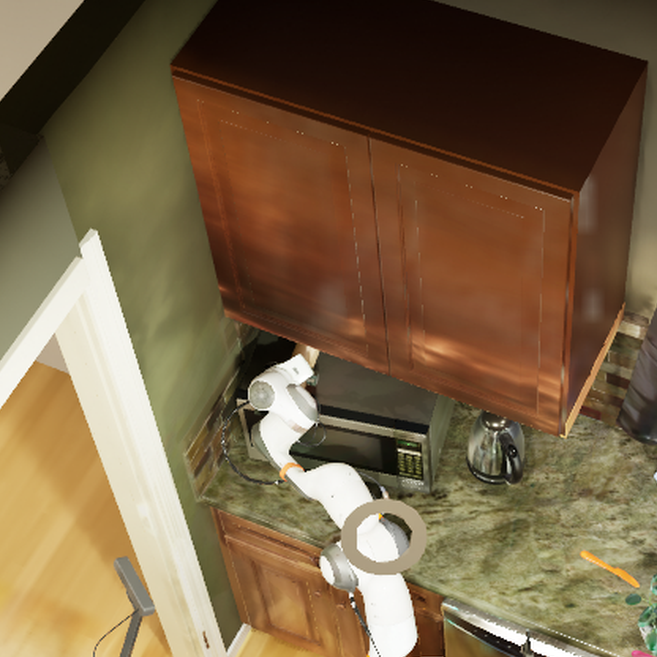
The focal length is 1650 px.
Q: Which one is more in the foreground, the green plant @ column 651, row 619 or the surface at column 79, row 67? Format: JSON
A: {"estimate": "surface at column 79, row 67"}
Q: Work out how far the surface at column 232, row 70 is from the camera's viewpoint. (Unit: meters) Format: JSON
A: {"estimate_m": 3.51}
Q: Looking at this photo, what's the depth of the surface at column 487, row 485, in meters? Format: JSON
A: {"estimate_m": 4.47}
